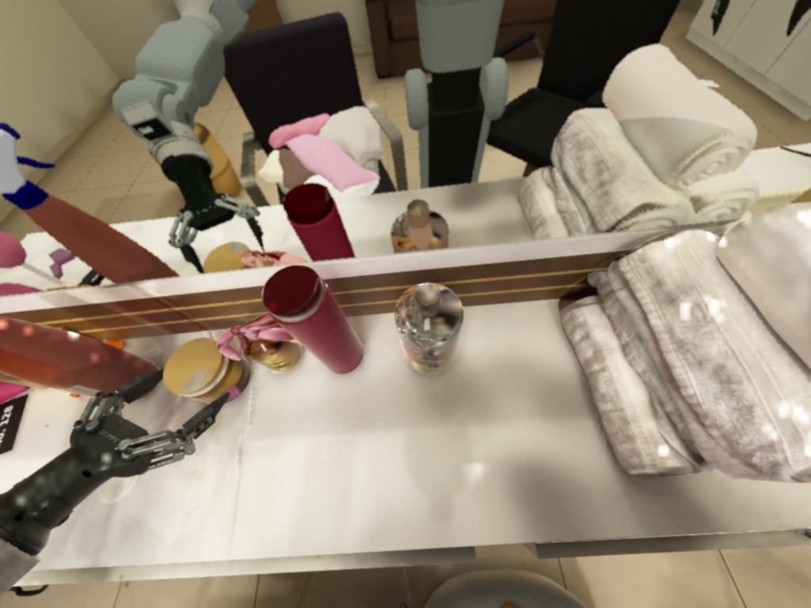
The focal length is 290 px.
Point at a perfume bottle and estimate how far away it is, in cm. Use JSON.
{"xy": [260, 334], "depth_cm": 36.9}
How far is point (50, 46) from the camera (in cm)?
16.7
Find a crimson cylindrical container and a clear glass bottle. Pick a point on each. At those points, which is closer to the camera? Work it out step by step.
Crimson cylindrical container: pixel (344, 351), depth: about 36.9 cm
Clear glass bottle: pixel (435, 344), depth: about 31.6 cm
Compare the depths: 31.6 < 36.9
Closer: clear glass bottle
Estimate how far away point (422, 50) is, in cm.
17.9
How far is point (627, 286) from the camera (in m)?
0.335
